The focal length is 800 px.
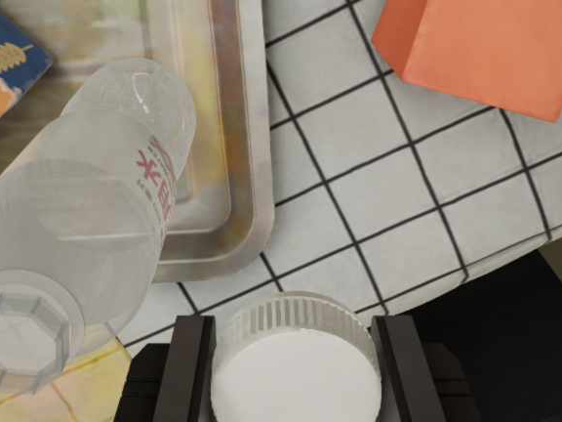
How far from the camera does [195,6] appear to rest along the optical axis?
36.6 centimetres

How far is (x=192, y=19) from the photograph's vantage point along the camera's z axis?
1.209ft

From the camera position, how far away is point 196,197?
0.402 meters

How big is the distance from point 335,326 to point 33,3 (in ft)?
0.941

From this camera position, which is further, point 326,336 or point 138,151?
point 138,151

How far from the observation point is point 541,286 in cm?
57.8

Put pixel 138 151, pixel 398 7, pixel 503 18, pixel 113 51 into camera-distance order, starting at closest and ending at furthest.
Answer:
pixel 138 151
pixel 503 18
pixel 398 7
pixel 113 51

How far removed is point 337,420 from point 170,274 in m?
0.276

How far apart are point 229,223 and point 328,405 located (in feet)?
0.898

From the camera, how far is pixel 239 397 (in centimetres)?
13.4

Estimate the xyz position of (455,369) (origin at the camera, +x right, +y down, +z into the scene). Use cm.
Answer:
(2.9, 2.7, 13.4)

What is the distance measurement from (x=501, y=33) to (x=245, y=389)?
221 millimetres

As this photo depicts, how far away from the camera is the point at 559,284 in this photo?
57.1cm

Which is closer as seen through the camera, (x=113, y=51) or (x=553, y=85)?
(x=553, y=85)

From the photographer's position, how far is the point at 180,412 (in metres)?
0.117

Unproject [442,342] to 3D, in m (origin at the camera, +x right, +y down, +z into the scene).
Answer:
(0.116, 0.094, 0.572)

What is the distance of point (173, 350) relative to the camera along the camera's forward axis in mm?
132
